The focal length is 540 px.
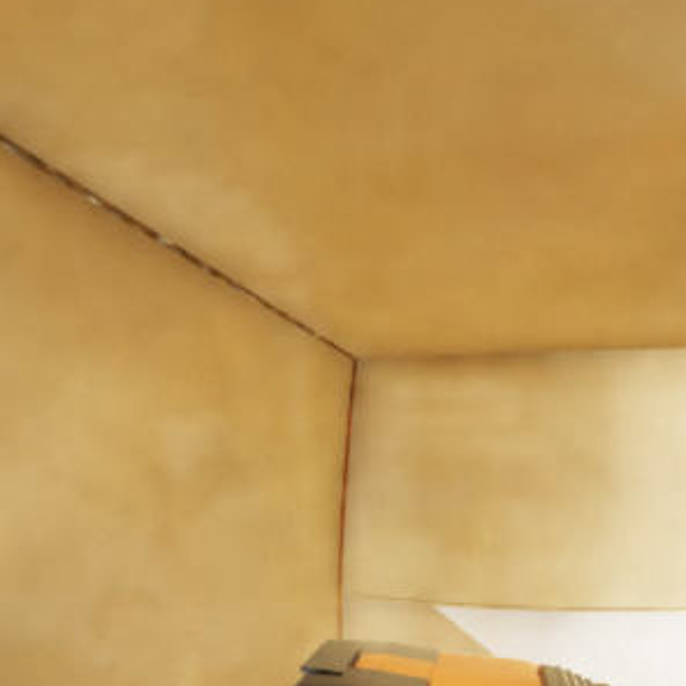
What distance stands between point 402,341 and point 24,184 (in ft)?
0.478

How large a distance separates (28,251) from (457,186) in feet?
0.284

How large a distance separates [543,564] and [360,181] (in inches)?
5.92

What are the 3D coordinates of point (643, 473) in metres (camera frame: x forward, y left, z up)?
(0.171, -0.108, -0.046)

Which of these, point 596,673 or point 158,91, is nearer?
point 158,91

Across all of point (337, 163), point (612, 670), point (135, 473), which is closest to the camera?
point (337, 163)

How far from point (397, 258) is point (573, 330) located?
0.077 meters

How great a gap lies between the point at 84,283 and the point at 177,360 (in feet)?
0.115

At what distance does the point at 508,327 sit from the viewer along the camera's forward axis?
182 millimetres

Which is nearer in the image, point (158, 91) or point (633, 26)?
point (633, 26)

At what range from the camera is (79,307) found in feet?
0.362

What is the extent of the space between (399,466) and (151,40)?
17.8cm

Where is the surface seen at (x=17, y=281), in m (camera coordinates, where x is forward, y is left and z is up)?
(0.096, 0.065, 0.014)

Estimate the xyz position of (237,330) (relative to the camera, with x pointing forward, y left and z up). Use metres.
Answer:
(0.162, 0.032, 0.004)

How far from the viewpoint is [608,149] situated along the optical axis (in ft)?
0.279

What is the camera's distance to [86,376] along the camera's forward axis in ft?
0.366

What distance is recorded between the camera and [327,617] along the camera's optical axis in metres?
0.198

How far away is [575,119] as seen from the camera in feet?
0.261

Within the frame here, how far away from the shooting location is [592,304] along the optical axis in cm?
15.3

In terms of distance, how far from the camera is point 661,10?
5.4cm

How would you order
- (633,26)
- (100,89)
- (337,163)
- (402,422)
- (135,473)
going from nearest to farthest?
(633,26) → (100,89) → (337,163) → (135,473) → (402,422)

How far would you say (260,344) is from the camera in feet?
0.568

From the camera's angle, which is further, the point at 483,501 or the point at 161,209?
the point at 483,501
